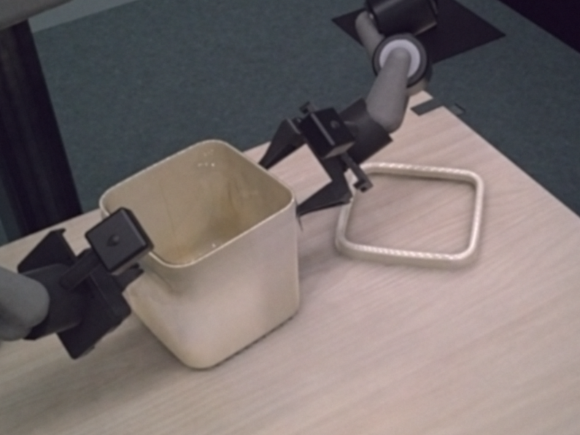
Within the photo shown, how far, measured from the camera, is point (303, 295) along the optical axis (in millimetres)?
1048

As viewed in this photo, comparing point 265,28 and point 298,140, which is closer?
point 298,140

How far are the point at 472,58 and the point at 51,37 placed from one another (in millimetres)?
1157

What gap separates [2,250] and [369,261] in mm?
428

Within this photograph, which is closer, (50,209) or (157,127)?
(50,209)

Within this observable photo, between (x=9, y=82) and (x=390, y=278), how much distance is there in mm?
587

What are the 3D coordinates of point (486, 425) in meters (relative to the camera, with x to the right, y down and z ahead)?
(0.185, 0.196, 0.905)

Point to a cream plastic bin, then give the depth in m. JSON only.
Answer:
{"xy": [273, 288], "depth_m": 0.971}

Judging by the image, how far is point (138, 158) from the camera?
2262 mm

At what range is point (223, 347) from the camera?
3.180ft

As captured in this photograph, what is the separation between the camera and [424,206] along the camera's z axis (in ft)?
3.745

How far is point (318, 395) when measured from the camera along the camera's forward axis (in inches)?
37.22

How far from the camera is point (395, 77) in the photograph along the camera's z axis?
94.9cm

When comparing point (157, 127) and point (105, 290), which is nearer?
point (105, 290)

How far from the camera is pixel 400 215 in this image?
1.132 metres

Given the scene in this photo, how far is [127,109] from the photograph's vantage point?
7.920 ft

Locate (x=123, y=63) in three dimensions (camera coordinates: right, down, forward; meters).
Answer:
(-0.441, -0.407, 2.572)

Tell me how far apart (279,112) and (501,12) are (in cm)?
73.7
